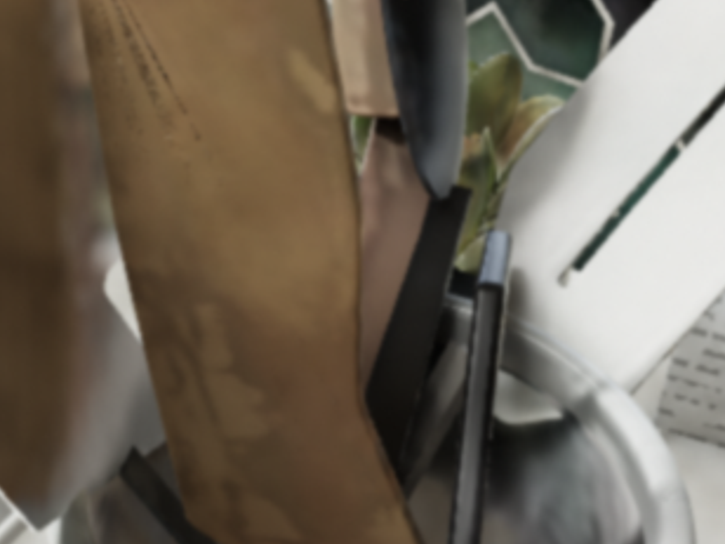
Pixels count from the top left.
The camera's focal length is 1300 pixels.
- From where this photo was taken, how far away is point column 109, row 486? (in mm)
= 307
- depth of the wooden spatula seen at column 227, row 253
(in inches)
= 9.9
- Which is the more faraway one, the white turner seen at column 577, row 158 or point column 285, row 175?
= white turner seen at column 577, row 158
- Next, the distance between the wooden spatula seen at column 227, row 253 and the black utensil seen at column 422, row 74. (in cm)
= 7.6
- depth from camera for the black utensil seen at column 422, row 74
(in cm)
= 30.2
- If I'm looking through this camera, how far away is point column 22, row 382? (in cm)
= 23.8
